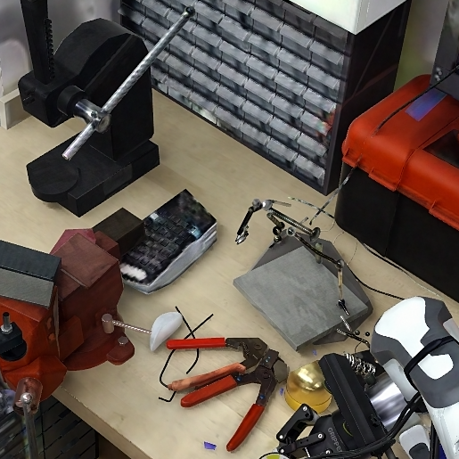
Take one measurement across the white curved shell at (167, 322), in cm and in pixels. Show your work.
Real size ≈ 6.3 cm
Opposite edges: (149, 341), (178, 312)
Size in the image = √((178 − 149)² + (341 − 312)²) = 41 px
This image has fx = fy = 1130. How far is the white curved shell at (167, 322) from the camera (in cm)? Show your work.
Depth = focal length × real size ÷ size in the image = 1130 × 6.3 ÷ 41 = 173.6 cm
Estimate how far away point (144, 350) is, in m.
1.643
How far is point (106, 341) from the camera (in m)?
1.615
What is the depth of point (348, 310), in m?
1.677
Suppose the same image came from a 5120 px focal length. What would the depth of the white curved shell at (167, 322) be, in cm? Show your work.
Depth = focal length × real size ÷ size in the image = 5120 × 6.3 ÷ 41 = 786.7 cm
